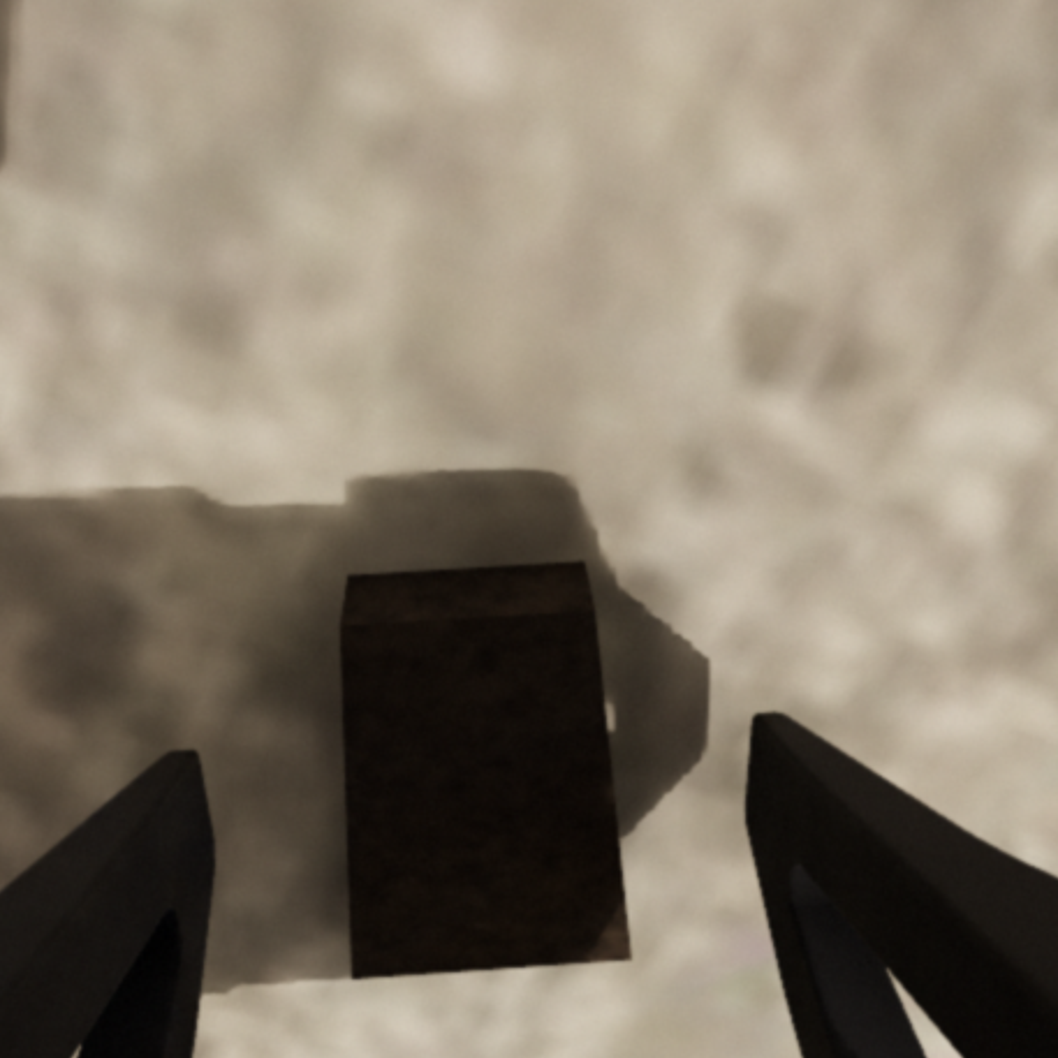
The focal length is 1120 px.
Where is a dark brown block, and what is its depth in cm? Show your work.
Location: (438, 725)
Edges: (345, 777), (610, 759)
Span in pixels = √((610 − 345)² + (777 − 759)²) = 266 px
Real span ≈ 2.8 cm
Depth = focal length × real span / span in pixels = 1120 × 2.8 / 266 = 11.8 cm
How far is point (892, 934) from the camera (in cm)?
7.9
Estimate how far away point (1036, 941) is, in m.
0.066
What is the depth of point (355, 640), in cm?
10.6
